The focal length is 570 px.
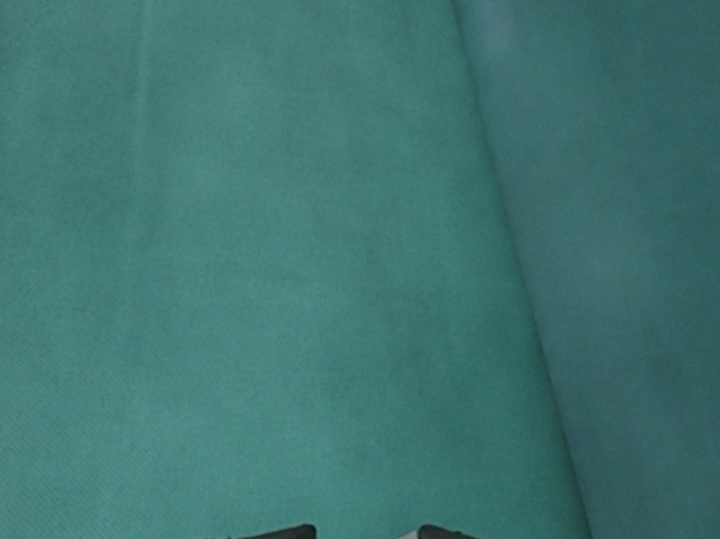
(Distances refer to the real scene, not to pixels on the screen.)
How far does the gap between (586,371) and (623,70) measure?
173mm

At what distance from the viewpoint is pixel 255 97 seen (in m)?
0.33

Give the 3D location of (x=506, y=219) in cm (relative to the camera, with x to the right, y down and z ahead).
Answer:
(9.4, -3.2, 36.0)

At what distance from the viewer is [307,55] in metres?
0.36

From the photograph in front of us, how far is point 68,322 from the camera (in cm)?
23.8

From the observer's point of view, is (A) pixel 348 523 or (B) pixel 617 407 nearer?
(A) pixel 348 523

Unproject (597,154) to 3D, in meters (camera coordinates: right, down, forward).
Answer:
(0.140, -0.068, 0.327)

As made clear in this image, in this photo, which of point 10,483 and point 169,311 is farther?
point 169,311

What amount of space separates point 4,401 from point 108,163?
0.11 m

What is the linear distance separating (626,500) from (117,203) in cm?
28.1

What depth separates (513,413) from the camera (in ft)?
0.98

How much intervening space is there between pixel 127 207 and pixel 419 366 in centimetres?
15.8

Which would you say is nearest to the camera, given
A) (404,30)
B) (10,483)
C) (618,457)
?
(10,483)

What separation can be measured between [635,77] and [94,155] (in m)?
0.28

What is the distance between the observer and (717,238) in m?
0.26

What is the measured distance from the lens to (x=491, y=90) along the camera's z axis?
393mm

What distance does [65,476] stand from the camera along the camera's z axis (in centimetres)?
21.5

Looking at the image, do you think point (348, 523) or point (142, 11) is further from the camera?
point (142, 11)

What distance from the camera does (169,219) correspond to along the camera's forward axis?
274 mm

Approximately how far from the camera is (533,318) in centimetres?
33.2

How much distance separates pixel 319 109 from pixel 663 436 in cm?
25.6

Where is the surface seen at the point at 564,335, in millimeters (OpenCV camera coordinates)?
(116, 37, 316)

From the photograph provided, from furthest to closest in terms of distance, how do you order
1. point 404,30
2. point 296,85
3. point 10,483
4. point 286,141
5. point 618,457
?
point 404,30 → point 296,85 → point 286,141 → point 618,457 → point 10,483
